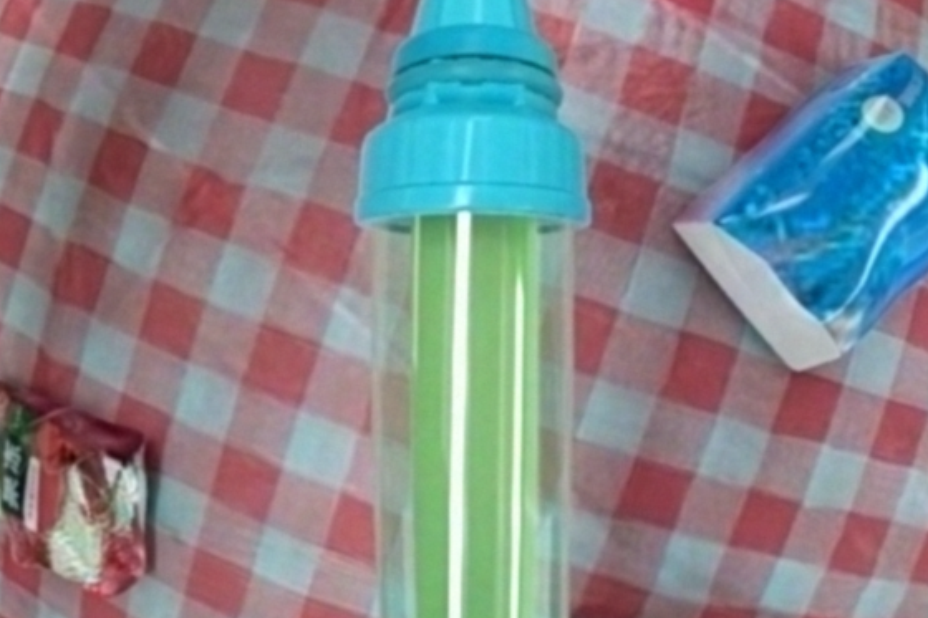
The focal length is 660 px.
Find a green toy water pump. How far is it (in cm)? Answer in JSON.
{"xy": [474, 373], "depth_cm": 7.4}
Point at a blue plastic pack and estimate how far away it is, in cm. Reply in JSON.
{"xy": [874, 199], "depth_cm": 23.1}
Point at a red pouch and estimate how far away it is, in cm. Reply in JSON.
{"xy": [77, 507], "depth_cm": 24.9}
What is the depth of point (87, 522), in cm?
24.9
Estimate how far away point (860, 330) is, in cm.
24.3
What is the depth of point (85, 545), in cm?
25.0
